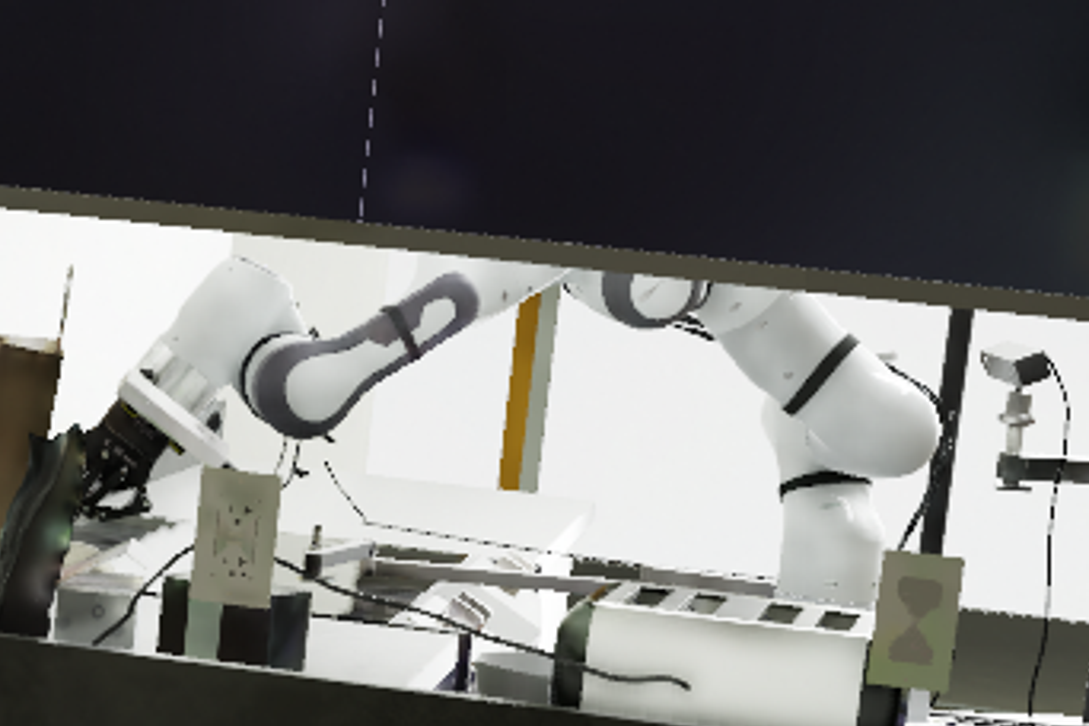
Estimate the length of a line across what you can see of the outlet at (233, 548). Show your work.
True size ≈ 11.2 cm
Endpoints: (228, 604), (242, 471)
Apparent size = √((242 - 228)² + (604 - 471)²) = 134 px
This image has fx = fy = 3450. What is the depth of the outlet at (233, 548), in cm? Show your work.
Depth = focal length · true size / apparent size = 3450 · 11.2 / 134 = 288.4 cm
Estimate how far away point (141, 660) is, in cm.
290.2
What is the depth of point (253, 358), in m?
3.580
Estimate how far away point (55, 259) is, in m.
4.622
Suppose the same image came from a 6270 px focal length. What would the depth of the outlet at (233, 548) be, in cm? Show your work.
Depth = focal length · true size / apparent size = 6270 · 11.2 / 134 = 524.1 cm
